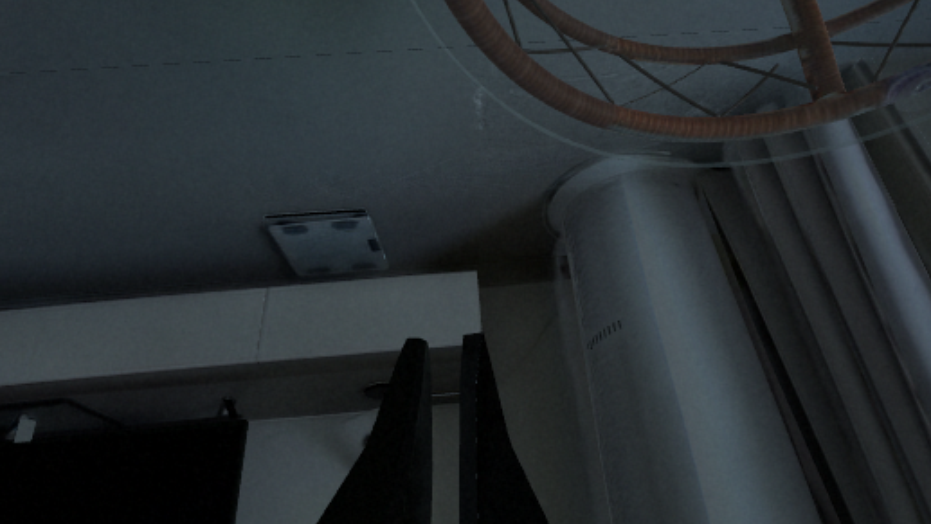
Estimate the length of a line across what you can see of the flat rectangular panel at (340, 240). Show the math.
Real size: about 25.3 cm
Edges: (277, 244), (378, 238)
Size in pixels = sqrt((378 - 277)^2 + (244 - 238)^2) = 101 px
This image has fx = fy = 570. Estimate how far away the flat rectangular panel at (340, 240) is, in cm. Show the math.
Depth = focal length * real size / size in pixels = 570 * 25.3 / 101 = 142.8 cm
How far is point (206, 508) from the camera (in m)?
1.129
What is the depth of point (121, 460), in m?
1.180
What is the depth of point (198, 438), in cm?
120.2
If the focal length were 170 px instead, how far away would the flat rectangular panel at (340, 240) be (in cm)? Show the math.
Depth = focal length * real size / size in pixels = 170 * 25.3 / 101 = 42.6 cm
